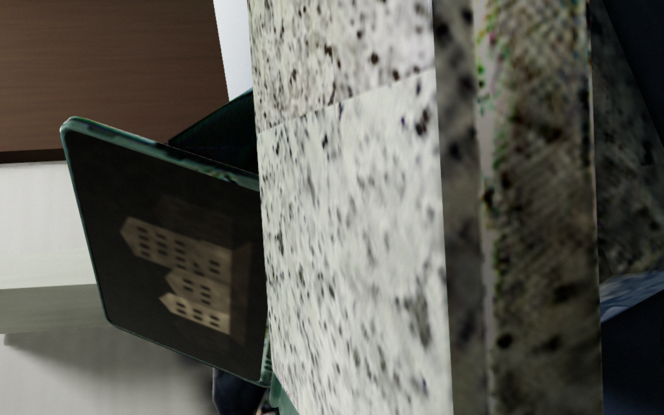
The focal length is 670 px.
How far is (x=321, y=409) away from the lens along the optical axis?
14.3cm

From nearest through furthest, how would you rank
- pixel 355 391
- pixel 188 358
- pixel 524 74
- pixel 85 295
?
1. pixel 524 74
2. pixel 355 391
3. pixel 85 295
4. pixel 188 358

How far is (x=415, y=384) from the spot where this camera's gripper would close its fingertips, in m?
0.019

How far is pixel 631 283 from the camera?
0.119 metres

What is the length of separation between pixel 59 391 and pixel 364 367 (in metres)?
1.755

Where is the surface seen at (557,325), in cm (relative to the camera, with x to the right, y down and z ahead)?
(2.7, 1.4, 8.0)

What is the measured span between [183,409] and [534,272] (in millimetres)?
1737

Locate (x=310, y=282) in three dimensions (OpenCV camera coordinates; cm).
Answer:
(-0.5, 1.6, 14.5)

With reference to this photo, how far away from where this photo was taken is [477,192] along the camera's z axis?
7.6 cm

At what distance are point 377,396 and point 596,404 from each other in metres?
0.033

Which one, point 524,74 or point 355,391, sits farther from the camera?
point 355,391

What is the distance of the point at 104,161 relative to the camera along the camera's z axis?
1.478ft

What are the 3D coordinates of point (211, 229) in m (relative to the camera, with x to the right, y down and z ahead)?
(-0.084, 0.015, 0.467)

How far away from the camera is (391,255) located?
0.092 m

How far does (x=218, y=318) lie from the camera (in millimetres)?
546

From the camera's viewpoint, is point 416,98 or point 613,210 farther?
point 613,210

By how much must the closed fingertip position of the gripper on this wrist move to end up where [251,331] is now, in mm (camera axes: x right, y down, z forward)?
(-60, 88, 457)

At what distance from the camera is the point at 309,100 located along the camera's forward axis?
0.133 meters

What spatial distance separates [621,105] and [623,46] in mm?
16

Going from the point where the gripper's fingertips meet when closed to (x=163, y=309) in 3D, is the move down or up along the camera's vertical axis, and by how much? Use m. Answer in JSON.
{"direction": "down", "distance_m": 0.074}

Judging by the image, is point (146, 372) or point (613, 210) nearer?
point (613, 210)

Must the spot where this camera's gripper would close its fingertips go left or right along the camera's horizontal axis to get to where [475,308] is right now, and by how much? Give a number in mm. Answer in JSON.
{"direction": "right", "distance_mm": 21}

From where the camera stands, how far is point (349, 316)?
11.6cm

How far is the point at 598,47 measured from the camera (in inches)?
5.31

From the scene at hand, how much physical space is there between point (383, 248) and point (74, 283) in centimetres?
166.0

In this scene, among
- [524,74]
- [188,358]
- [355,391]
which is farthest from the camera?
[188,358]
